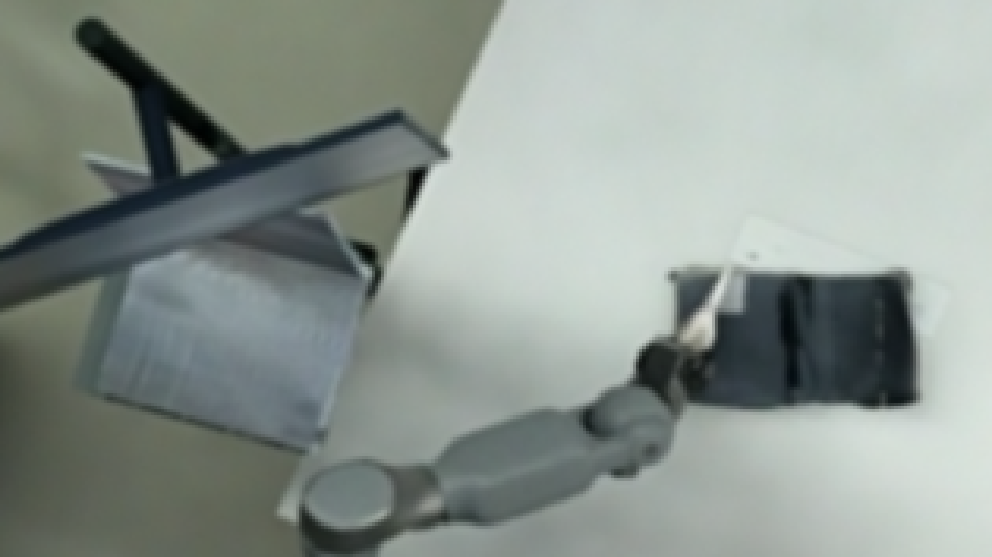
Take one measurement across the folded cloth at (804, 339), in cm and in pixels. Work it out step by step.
Actual span ~ 17.9 cm
Edges: (804, 273), (804, 405)
Span in pixels = 405 - 273 = 132 px
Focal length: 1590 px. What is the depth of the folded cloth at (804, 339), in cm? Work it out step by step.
Distance = focal length * actual span / span in pixels = 1590 * 17.9 / 132 = 215.6 cm
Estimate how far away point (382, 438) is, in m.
2.227
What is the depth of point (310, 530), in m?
1.703
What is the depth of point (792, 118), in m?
2.194
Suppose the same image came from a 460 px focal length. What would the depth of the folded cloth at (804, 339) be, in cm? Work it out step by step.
Distance = focal length * actual span / span in pixels = 460 * 17.9 / 132 = 62.4 cm
